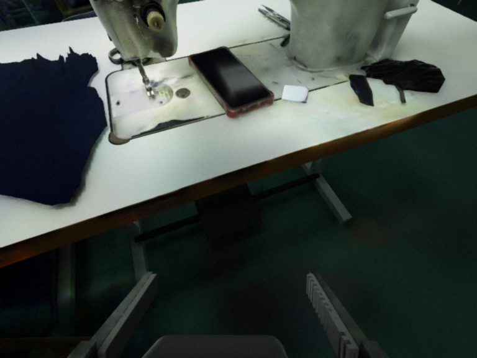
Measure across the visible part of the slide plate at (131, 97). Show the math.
Physical size ≈ 5.3 cm
Edges: (111, 106), (144, 98)
Size in the image = √((144 - 111)² + (106 - 98)²) = 34 px
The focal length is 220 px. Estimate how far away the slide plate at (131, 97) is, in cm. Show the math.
Distance = focal length · physical size / size in the image = 220 · 5.3 / 34 = 34.3 cm
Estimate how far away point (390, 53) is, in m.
0.417
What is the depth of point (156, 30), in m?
0.248
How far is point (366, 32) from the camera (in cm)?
37.6
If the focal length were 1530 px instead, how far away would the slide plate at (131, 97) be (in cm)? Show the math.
Distance = focal length · physical size / size in the image = 1530 · 5.3 / 34 = 238.5 cm
